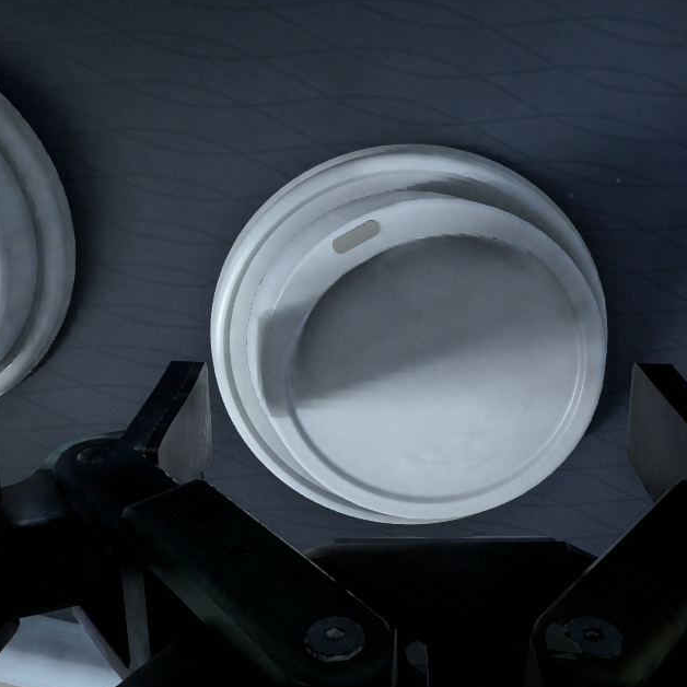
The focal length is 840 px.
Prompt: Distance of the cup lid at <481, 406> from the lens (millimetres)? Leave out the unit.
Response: 183

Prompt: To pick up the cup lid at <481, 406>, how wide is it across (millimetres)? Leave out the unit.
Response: 86

